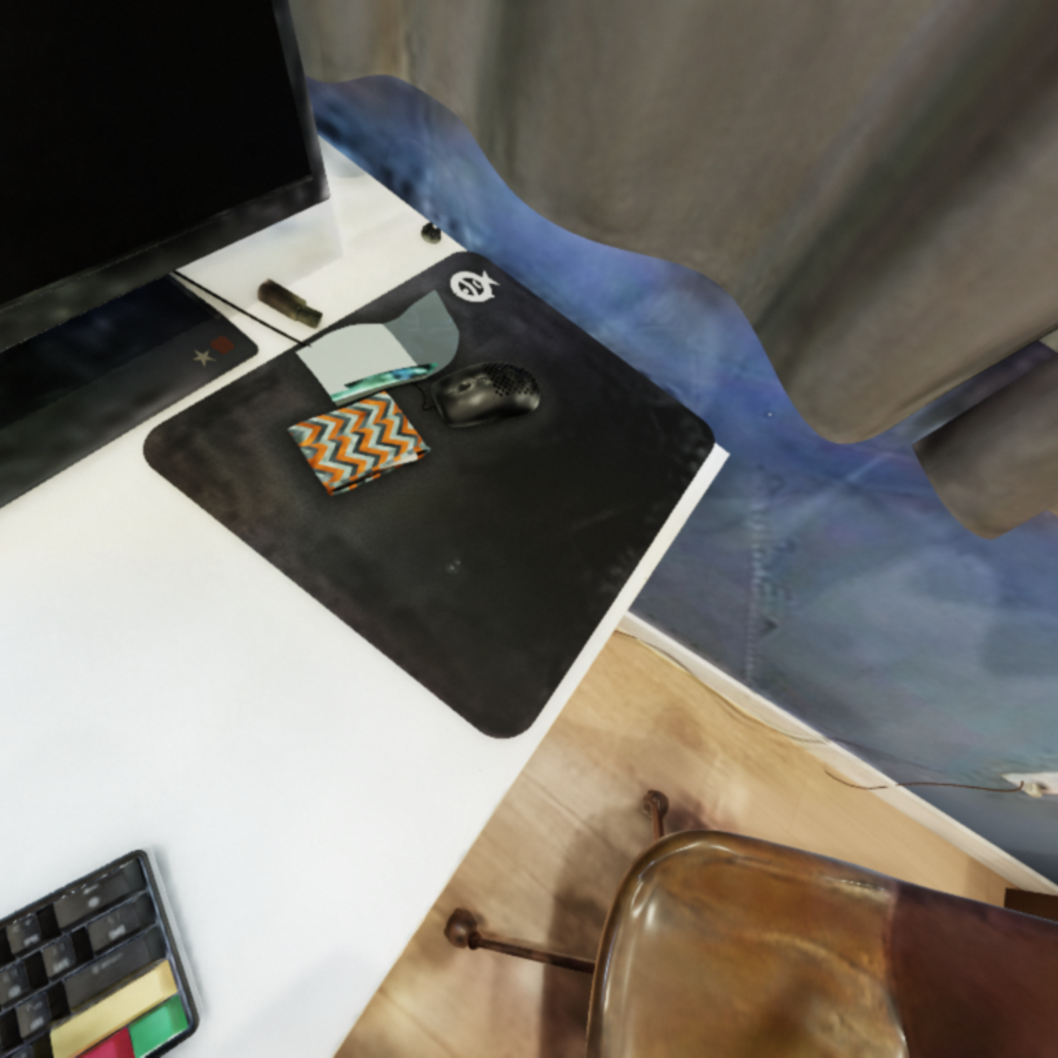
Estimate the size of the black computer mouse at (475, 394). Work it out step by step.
Actual span ≈ 11.3 cm
Edge pixels: (435, 402), (537, 382)
Apparent span = √((537 - 435)² + (402 - 382)²) = 104 px
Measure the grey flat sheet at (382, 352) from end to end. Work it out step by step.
Actual span ≈ 14.8 cm
Edge pixels: (318, 379), (454, 323)
Apparent span = √((454 - 318)² + (379 - 323)²) = 147 px
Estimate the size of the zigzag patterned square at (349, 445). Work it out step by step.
Actual span ≈ 9.8 cm
Edge pixels: (310, 463), (407, 419)
Apparent span = √((407 - 310)² + (463 - 419)²) = 107 px
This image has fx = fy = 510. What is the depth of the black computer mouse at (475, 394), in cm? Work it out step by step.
Distance = focal length × actual span / apparent span = 510 × 11.3 / 104 = 55.4 cm
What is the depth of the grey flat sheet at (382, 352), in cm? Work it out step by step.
Distance = focal length × actual span / apparent span = 510 × 14.8 / 147 = 51.3 cm
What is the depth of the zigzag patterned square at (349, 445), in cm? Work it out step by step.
Distance = focal length × actual span / apparent span = 510 × 9.8 / 107 = 46.7 cm
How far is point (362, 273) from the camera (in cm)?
58.6
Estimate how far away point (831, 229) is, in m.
0.437
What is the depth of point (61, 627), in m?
0.360
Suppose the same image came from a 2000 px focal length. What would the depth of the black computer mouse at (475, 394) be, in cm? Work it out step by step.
Distance = focal length × actual span / apparent span = 2000 × 11.3 / 104 = 217.3 cm
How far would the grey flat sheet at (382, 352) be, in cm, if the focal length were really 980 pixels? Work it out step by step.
Distance = focal length × actual span / apparent span = 980 × 14.8 / 147 = 98.7 cm
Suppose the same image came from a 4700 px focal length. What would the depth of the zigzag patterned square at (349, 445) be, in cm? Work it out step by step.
Distance = focal length × actual span / apparent span = 4700 × 9.8 / 107 = 430.5 cm
